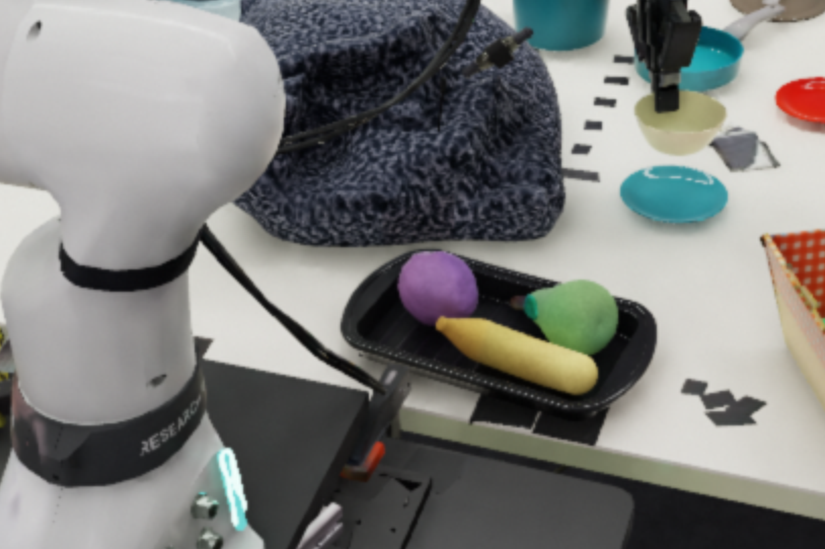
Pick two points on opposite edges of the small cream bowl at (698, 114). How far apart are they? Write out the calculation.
Actual size ≈ 8.3 cm
Opposite edges: (636, 122), (723, 122)
Size in pixels = 723 - 636 = 87 px
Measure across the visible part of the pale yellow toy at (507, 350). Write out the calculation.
Actual size ≈ 13.4 cm
Opposite edges: (436, 325), (595, 381)
Size in pixels = sqrt((595 - 436)^2 + (381 - 325)^2) = 169 px
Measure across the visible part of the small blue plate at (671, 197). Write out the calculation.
Actual size ≈ 9.8 cm
Opposite edges: (620, 193), (727, 193)
Size in pixels = 727 - 620 = 107 px
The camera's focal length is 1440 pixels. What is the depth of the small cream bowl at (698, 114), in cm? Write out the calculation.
Depth = focal length * actual size / size in pixels = 1440 * 8.3 / 87 = 137.4 cm
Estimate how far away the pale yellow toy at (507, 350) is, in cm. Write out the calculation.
Depth = focal length * actual size / size in pixels = 1440 * 13.4 / 169 = 114.2 cm
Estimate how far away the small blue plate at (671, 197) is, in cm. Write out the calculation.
Depth = focal length * actual size / size in pixels = 1440 * 9.8 / 107 = 131.9 cm
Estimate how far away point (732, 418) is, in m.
1.125
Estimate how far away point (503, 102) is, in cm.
136.2
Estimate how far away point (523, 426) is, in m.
1.138
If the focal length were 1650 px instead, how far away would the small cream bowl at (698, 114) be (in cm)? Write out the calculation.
Depth = focal length * actual size / size in pixels = 1650 * 8.3 / 87 = 157.4 cm
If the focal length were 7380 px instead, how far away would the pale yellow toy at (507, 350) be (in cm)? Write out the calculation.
Depth = focal length * actual size / size in pixels = 7380 * 13.4 / 169 = 585.2 cm
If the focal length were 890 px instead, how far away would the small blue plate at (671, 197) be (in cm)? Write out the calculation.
Depth = focal length * actual size / size in pixels = 890 * 9.8 / 107 = 81.5 cm
